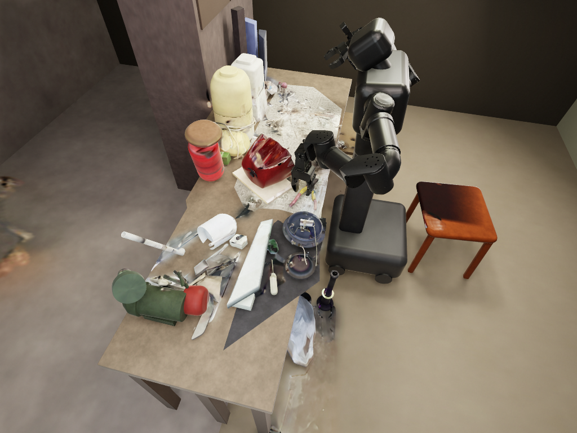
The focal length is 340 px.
the orange stool at x=467, y=206 depth from viewpoint - 1.9 m
Euclidean the white curved cover at x=214, y=231–point x=386, y=420 - 1.2 m
point-to-point distance the red cylindrical container at x=196, y=134–the green cylinder at x=182, y=300 - 0.6 m
the pale yellow rounded container at x=240, y=132 distance to camera - 1.7 m
the pale yellow rounded container at x=240, y=132 distance from the dark blue round disc at x=314, y=232 - 0.7 m
